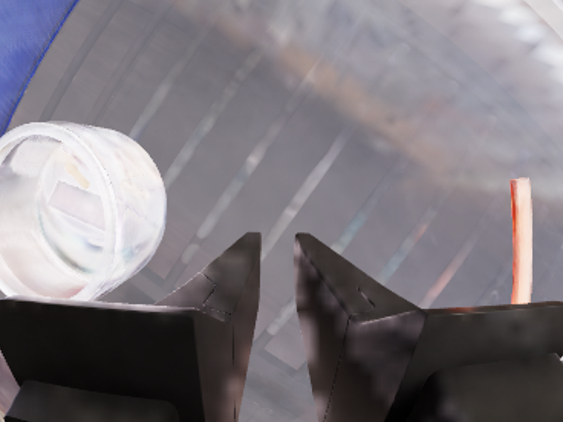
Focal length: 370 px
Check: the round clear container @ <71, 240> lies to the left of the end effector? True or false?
true

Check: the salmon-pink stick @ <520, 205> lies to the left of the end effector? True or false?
false

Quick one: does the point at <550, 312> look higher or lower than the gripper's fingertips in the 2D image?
The point at <550, 312> is lower in the 2D image.

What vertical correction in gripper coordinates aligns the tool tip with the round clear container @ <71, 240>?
The gripper should go 0.026 m down.

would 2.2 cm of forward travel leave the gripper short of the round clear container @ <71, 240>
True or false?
true

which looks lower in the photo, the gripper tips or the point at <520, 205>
The gripper tips are lower in the photo.

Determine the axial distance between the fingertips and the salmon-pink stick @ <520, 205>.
Looks like 0.036 m.

